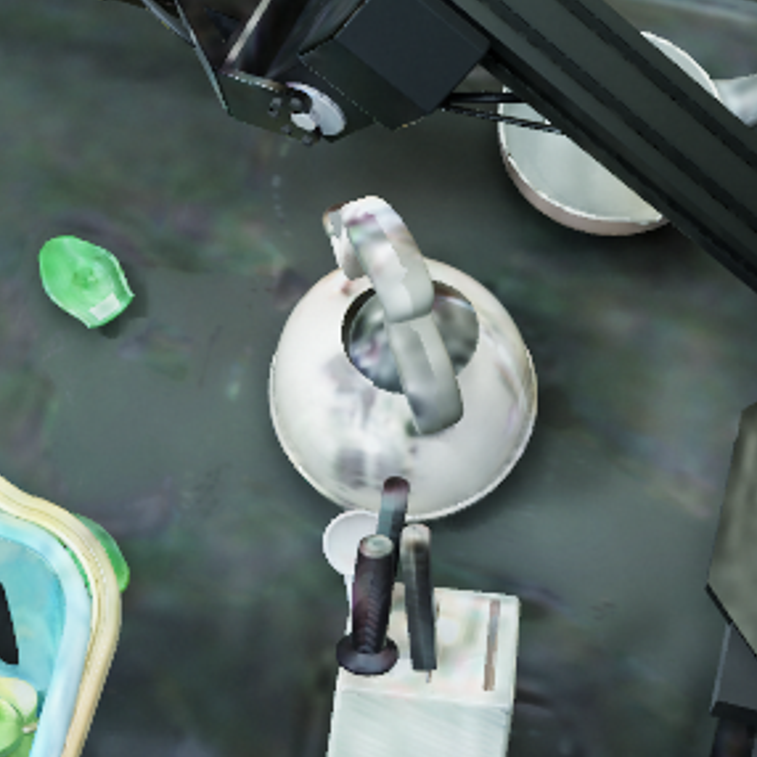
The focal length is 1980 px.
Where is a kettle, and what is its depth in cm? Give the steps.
Location: (332, 408)
Opposite edges: (299, 302), (505, 478)
Apparent size = sqrt((505 - 299)^2 + (478 - 302)^2) = 271 px
Real size ≈ 12.4 cm
Distance from the camera = focal length * real size / apparent size = 1980 * 12.4 / 271 = 90.6 cm
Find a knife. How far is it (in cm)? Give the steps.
Location: (424, 610)
Opposite edges: (413, 524), (425, 671)
Apparent size = sqrt((425 - 413)^2 + (671 - 524)^2) = 147 px
Real size ≈ 5.9 cm
Distance from the camera = focal length * real size / apparent size = 1980 * 5.9 / 147 = 79.5 cm
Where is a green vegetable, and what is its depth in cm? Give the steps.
Location: (104, 287)
Opposite edges: (57, 304), (108, 253)
Apparent size = sqrt((108 - 57)^2 + (304 - 253)^2) = 72 px
Real size ≈ 3.7 cm
Distance from the camera = focal length * real size / apparent size = 1980 * 3.7 / 72 = 101.8 cm
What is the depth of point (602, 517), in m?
0.93
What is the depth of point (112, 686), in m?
0.88
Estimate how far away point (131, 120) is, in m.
1.02
